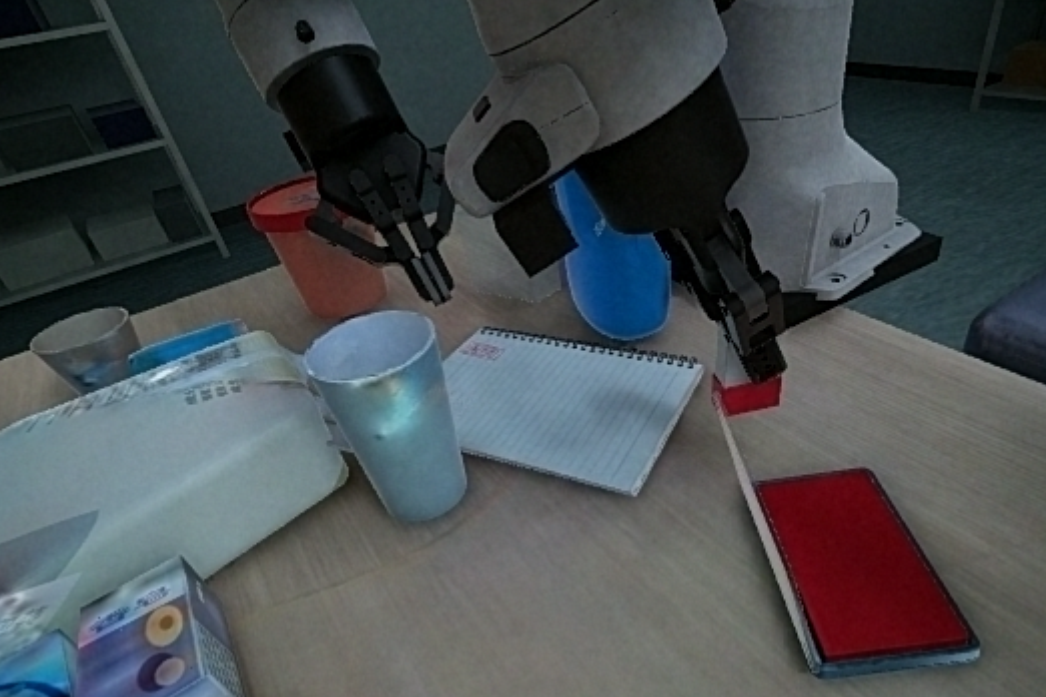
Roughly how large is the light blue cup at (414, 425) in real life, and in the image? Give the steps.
True size ≈ 13.1 cm
Edge pixels: (352, 318), (458, 500)
Apparent size = √((458 − 352)² + (500 − 318)²) = 211 px
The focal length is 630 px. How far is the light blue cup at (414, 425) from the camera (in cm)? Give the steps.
Depth = focal length × true size / apparent size = 630 × 13.1 / 211 = 39.1 cm
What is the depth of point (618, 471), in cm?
40.9
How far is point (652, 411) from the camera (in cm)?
45.2
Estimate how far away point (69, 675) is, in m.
0.303
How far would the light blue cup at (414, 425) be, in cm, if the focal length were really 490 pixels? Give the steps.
Depth = focal length × true size / apparent size = 490 × 13.1 / 211 = 30.4 cm
